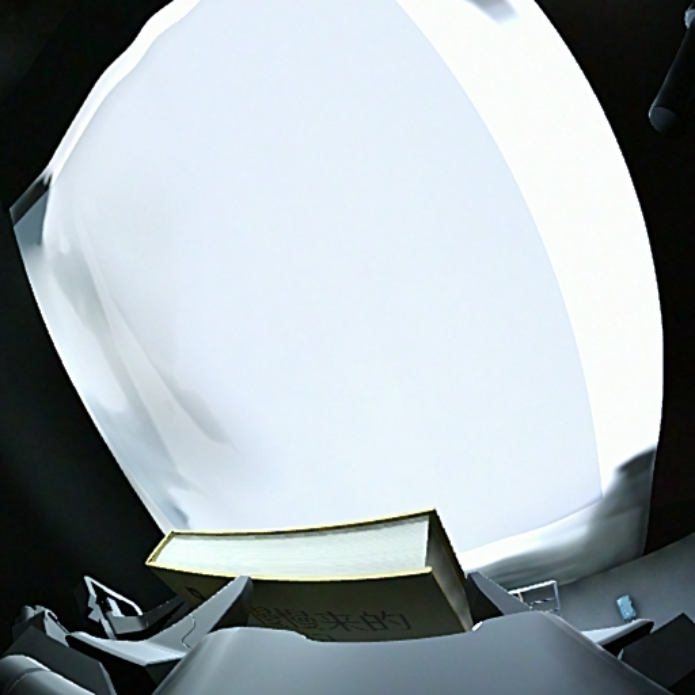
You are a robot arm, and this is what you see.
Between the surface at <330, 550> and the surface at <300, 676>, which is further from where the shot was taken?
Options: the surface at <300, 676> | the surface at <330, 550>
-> the surface at <330, 550>
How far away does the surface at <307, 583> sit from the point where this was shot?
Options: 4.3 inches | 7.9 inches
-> 4.3 inches
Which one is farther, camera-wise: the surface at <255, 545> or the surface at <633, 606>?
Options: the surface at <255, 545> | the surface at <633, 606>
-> the surface at <633, 606>
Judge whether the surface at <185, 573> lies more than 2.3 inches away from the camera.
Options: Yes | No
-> Yes
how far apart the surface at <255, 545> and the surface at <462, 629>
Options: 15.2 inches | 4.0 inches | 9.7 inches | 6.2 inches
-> 4.0 inches
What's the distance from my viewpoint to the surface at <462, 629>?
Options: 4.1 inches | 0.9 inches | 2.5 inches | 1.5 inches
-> 4.1 inches
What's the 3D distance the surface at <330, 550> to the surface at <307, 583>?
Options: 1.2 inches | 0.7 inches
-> 0.7 inches
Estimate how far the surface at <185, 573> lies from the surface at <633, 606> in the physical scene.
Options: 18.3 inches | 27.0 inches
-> 18.3 inches
